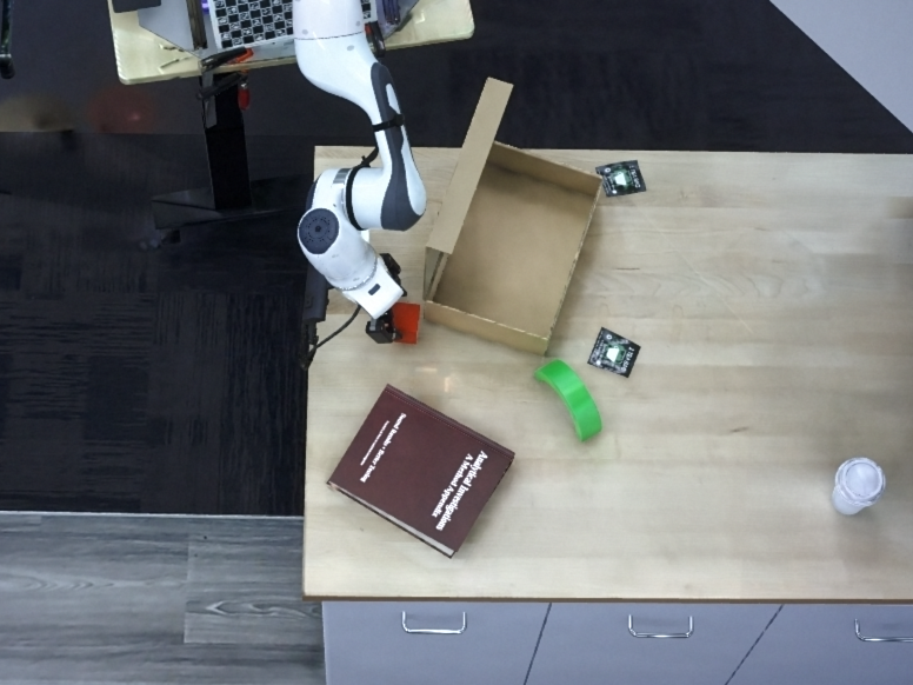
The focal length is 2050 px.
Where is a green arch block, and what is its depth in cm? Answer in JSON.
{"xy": [574, 398], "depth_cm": 334.1}
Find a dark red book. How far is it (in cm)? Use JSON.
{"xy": [406, 464], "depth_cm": 333.2}
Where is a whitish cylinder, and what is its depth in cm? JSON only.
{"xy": [868, 486], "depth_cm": 325.2}
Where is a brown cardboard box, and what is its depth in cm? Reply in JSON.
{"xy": [539, 201], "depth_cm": 354.3}
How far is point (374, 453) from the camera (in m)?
3.339
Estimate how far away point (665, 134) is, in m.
4.586
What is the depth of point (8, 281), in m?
4.457
